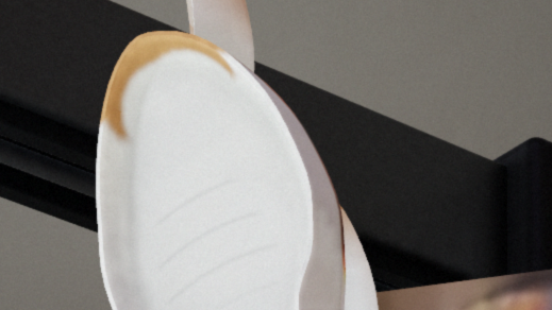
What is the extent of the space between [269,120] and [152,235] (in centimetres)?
6.5

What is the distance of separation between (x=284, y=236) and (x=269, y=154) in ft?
0.12

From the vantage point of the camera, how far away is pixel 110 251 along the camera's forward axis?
104.5 cm

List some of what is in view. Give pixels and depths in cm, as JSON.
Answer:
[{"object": "white sole", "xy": [271, 226], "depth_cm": 102.1}]

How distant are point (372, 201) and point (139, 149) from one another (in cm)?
72.4

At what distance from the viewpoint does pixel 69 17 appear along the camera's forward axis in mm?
1679

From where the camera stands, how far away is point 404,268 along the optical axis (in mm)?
1780

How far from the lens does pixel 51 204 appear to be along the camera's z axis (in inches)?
67.45

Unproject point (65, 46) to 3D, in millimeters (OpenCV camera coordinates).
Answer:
(-132, -68, 1668)

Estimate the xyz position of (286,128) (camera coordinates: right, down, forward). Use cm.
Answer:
(0.4, -1.0, 102.1)

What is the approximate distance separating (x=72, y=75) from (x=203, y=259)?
2.115ft

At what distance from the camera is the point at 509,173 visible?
1.86m

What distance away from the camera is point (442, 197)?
1815mm

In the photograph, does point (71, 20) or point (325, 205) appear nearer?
point (325, 205)

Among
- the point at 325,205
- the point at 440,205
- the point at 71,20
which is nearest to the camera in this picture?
the point at 325,205

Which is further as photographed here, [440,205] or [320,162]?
[440,205]

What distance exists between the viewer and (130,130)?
1.06 metres

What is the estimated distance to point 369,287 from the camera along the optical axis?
3.338 ft
